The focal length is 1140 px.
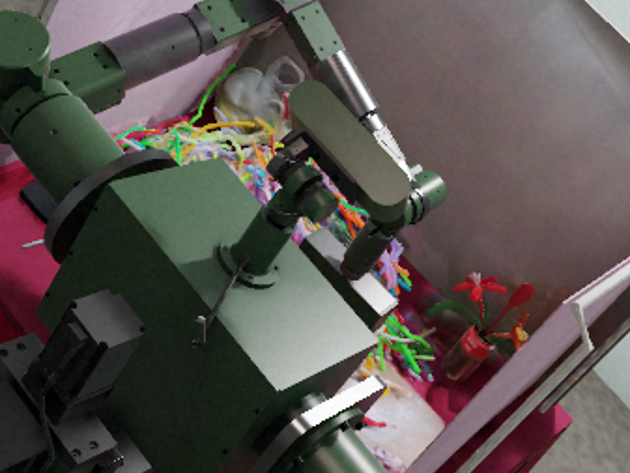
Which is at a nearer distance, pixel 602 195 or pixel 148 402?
pixel 148 402

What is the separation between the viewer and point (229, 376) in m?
1.070

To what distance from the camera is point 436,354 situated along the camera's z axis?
1946 mm

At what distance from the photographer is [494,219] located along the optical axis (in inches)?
77.53

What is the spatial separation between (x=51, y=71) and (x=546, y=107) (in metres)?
0.869

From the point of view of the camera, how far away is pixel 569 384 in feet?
6.341

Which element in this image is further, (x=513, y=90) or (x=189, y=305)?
(x=513, y=90)

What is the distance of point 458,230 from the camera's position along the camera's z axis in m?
2.017

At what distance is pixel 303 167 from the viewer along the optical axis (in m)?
1.060

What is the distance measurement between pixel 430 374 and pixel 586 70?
56.2 cm

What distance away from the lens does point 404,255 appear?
2099 millimetres

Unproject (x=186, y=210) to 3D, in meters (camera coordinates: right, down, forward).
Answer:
(-0.129, -0.026, 1.147)

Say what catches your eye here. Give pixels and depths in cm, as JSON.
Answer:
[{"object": "flower vase", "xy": [462, 367], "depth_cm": 189.5}]

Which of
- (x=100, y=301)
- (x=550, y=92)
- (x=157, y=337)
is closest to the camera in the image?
(x=100, y=301)

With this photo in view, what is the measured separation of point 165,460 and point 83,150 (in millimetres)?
336

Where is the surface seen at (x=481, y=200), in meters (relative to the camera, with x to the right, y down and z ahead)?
(0.290, -0.062, 1.973)

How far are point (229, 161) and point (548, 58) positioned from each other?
0.553 meters

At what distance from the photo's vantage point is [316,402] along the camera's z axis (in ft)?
3.688
